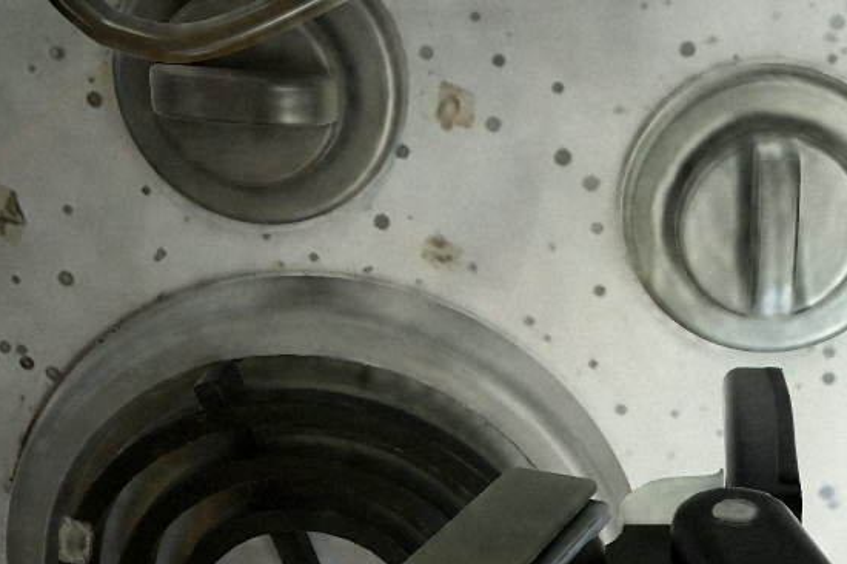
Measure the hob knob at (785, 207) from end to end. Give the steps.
Actual span ≈ 3.5 cm
Edges: (701, 292), (840, 153)
Apparent span = √((840 − 701)² + (292 − 153)²) = 197 px
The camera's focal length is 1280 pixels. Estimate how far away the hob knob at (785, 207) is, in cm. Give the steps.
Depth = focal length × actual span / apparent span = 1280 × 3.5 / 197 = 22.7 cm
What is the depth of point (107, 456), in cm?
25.7
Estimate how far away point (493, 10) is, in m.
0.226
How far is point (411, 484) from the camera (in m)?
0.242
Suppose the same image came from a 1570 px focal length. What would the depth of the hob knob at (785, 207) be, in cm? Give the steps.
Depth = focal length × actual span / apparent span = 1570 × 3.5 / 197 = 27.9 cm
